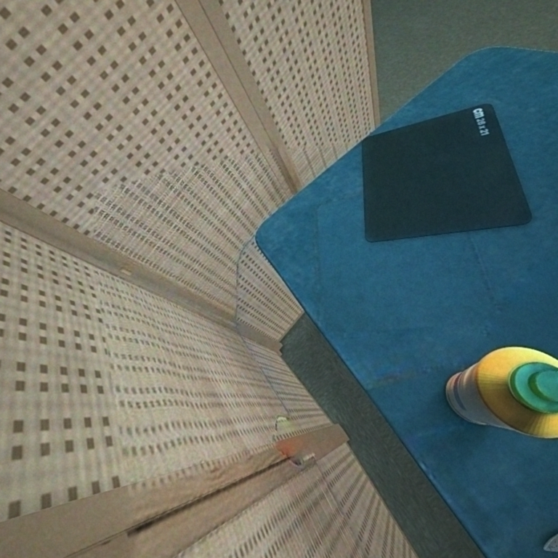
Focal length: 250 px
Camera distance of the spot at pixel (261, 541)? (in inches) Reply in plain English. 12.8 inches, roughly.
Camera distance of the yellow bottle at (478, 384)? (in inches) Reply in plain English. 7.8 inches, roughly.
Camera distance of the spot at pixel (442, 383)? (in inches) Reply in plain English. 13.9 inches, roughly.
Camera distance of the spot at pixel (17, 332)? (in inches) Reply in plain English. 10.6 inches, roughly.
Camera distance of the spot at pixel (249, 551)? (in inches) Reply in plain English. 11.9 inches, roughly.
